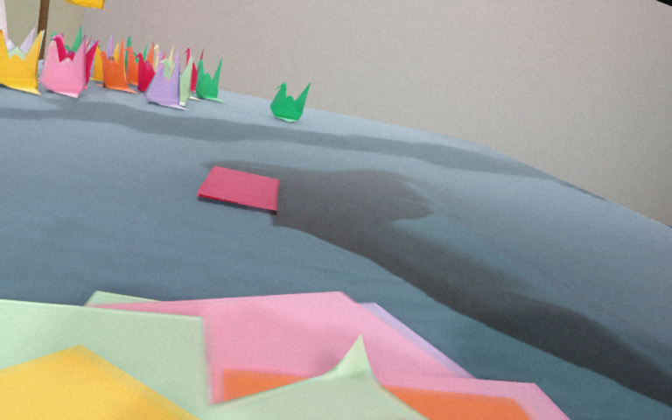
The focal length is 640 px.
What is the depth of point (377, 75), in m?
2.139
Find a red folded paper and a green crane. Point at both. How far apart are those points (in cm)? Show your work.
Red folded paper: at (229, 191), depth ≈ 29.8 cm
Green crane: at (286, 109), depth ≈ 68.3 cm
Offset in the image plane ≈ 9.9 cm
Depth offset = 68.3 - 29.8 = 38.5 cm
Total distance = √(offset in the image plane² + depth offset²) = √(9.9² + 38.5²) = 39.8 cm
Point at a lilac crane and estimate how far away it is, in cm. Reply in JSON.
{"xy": [159, 83], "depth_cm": 58.3}
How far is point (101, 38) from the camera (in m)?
2.002
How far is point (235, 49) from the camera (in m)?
2.061
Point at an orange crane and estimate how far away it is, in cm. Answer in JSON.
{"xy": [113, 73], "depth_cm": 62.1}
